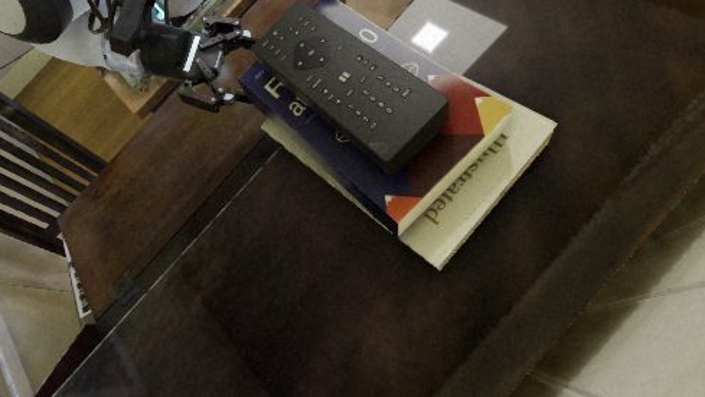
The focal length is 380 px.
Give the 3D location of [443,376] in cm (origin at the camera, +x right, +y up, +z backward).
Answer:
(6.0, -12.1, -26.0)

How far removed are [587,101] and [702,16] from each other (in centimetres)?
9.9

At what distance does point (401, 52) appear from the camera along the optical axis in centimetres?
29.2

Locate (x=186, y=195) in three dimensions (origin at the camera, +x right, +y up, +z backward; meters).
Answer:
(-0.321, 0.005, -0.694)

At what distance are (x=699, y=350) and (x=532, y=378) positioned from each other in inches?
8.79

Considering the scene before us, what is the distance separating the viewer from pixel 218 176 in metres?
0.684

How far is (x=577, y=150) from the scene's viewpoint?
29.0 cm

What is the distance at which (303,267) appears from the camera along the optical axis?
310 mm

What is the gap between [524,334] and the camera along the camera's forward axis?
0.258 metres

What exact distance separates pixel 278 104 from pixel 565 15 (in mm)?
247

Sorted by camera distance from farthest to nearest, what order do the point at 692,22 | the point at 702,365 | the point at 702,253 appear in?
the point at 692,22, the point at 702,253, the point at 702,365

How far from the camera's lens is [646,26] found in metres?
0.308

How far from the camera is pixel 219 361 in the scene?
301 millimetres

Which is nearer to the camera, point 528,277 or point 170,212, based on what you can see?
point 528,277

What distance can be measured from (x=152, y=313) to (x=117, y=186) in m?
0.576

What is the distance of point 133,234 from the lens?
2.303 ft

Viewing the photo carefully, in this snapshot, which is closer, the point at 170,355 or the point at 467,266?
the point at 467,266
